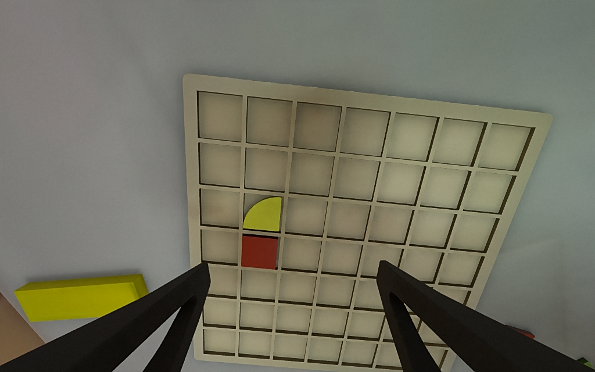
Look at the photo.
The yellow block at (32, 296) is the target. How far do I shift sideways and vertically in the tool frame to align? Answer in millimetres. left: 196, down: 52
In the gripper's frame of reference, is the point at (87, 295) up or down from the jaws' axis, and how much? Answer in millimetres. down: 50
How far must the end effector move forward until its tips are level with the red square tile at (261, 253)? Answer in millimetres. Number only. 33
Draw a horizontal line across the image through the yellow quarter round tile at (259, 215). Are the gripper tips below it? yes
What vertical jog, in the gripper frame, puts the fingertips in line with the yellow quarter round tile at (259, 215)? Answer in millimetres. up: 12
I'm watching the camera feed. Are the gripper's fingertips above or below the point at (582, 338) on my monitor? above
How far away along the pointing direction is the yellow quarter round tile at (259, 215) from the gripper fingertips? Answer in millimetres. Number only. 36
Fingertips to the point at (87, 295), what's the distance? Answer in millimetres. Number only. 165
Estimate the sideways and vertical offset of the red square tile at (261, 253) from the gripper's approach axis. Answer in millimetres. left: 24, down: 16
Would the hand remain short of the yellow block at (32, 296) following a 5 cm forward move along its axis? no
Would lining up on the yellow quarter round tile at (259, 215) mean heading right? no
